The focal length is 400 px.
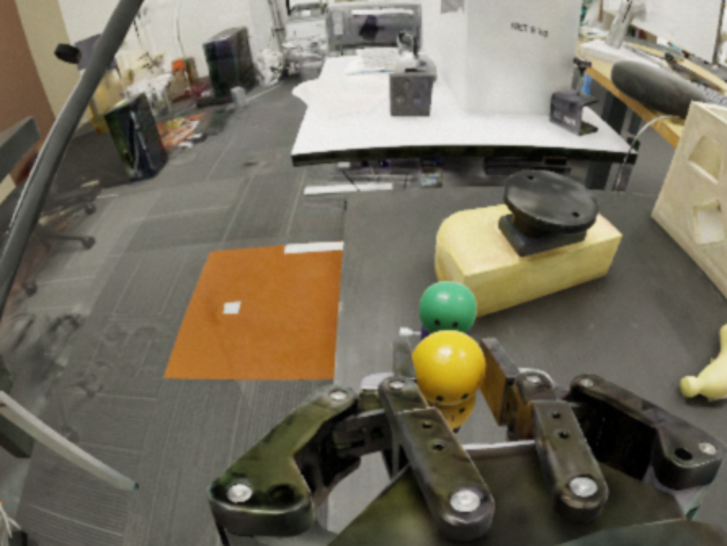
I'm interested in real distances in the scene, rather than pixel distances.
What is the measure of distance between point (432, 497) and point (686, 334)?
0.306m

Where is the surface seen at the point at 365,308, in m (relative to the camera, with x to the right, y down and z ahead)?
(0.001, 0.026, 0.296)

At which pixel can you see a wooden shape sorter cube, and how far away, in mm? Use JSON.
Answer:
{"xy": [704, 175], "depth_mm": 270}

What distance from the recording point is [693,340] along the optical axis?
0.786 ft

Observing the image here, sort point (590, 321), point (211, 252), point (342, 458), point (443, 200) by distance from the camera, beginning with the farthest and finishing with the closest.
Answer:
1. point (211, 252)
2. point (443, 200)
3. point (590, 321)
4. point (342, 458)

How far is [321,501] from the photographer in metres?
0.100

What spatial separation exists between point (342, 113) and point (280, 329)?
2.369 feet

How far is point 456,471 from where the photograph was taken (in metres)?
0.073

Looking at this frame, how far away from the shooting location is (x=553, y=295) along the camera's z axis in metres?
0.289

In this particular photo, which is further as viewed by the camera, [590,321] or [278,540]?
[590,321]

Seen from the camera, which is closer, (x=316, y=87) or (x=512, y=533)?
(x=512, y=533)

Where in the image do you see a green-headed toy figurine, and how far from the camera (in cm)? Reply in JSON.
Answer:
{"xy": [448, 304], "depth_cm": 21.3}

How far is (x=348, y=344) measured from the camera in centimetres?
27.3

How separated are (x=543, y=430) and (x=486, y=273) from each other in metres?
0.173

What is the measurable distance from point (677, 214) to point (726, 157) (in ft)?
0.296

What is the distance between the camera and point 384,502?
74 millimetres

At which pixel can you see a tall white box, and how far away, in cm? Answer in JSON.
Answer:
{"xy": [502, 4], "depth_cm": 60.1}

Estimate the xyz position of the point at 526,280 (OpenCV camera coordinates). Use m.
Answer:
(0.117, 0.004, 0.268)

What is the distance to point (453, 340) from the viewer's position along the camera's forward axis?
147mm

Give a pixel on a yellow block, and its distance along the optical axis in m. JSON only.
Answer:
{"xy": [518, 250], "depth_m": 0.254}

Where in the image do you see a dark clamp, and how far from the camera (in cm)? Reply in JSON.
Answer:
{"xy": [569, 107], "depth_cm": 66.8}

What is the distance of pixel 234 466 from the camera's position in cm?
8.1
